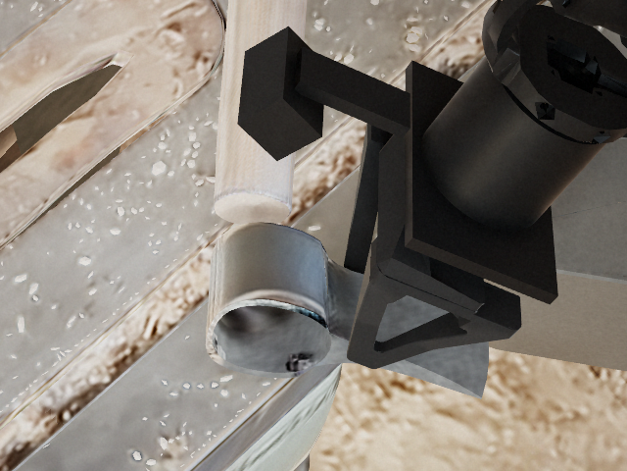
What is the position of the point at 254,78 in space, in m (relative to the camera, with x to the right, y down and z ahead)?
(-0.023, -0.060, 0.665)

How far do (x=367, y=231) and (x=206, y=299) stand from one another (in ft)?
0.329

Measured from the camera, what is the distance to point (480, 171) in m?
0.660

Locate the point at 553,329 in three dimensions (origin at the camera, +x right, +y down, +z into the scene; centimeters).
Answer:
(22.7, 8.9, 164.4)

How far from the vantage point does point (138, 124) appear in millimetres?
855

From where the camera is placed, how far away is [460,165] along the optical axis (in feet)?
2.180

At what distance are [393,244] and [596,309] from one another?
3.117ft

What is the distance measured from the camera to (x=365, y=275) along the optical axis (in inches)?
27.31

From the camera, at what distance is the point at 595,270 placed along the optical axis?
1541mm

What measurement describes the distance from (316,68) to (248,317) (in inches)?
5.93

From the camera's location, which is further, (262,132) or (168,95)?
(168,95)

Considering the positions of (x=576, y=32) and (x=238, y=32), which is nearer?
(x=576, y=32)

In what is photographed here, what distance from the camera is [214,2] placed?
889 millimetres

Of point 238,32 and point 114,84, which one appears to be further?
point 114,84

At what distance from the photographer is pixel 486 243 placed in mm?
669

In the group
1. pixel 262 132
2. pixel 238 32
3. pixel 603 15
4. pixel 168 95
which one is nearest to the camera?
pixel 603 15

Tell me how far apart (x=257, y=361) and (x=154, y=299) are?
86 mm

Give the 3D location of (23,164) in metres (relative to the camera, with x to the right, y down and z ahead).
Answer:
(-0.141, -0.035, 0.843)

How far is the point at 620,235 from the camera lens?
1.557m

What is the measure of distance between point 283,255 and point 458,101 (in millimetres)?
116

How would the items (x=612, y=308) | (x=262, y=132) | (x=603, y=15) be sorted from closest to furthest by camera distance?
(x=603, y=15) → (x=262, y=132) → (x=612, y=308)

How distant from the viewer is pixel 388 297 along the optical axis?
0.685 meters

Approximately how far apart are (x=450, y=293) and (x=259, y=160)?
0.132 m
